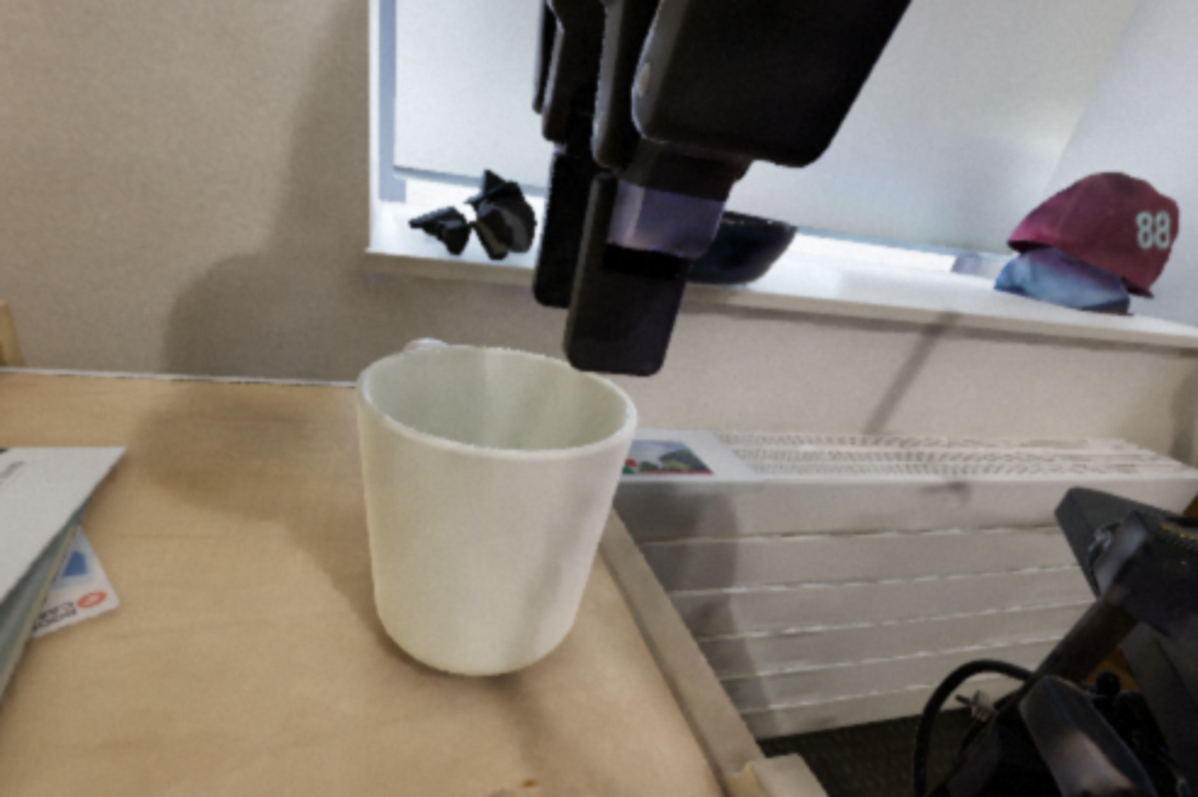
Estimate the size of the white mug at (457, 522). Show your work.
Physical size ≈ 12.1 cm
Endpoints: (414, 658), (513, 350)
Size in pixels = √((513 − 414)² + (658 − 350)²) = 324 px
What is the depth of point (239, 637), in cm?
20.8
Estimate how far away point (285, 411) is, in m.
0.37
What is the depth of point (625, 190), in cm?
9.8
